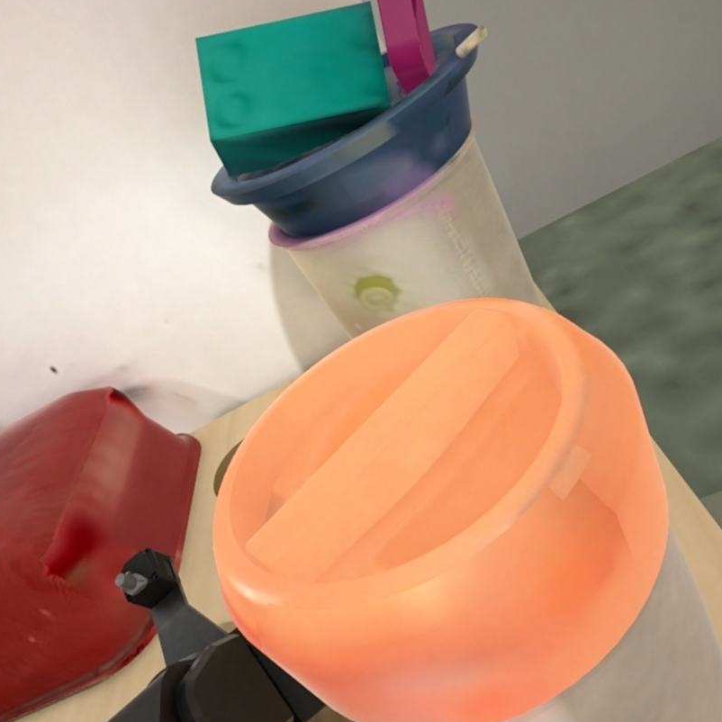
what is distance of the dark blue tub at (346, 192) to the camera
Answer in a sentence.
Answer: From the viewpoint of this photo, the dark blue tub at (346, 192) is 0.517 m away.
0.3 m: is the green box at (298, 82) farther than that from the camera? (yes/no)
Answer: yes
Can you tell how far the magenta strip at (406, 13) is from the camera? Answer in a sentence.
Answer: From where the picture was taken, the magenta strip at (406, 13) is about 0.465 m away.
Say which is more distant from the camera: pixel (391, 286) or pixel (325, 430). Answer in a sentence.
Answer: Measured from the camera, the farther of pixel (391, 286) and pixel (325, 430) is pixel (391, 286).
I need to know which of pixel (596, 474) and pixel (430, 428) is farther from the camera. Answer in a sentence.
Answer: Seen from the camera, of pixel (596, 474) and pixel (430, 428) the further one is pixel (430, 428).
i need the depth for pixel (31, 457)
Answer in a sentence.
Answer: Along the camera's viewing axis, pixel (31, 457) is 0.707 m out.
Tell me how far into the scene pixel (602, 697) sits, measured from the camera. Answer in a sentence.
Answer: The range from the camera to pixel (602, 697) is 0.229 m.
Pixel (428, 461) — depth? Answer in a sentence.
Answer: The distance from the camera to pixel (428, 461) is 0.258 m.
